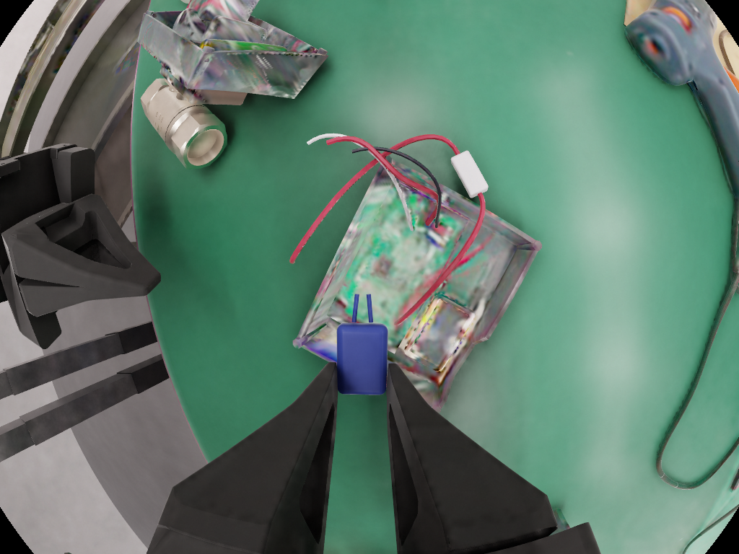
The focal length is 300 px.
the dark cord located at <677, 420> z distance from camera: 11 cm
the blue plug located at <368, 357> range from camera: 10 cm
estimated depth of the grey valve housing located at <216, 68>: 9 cm
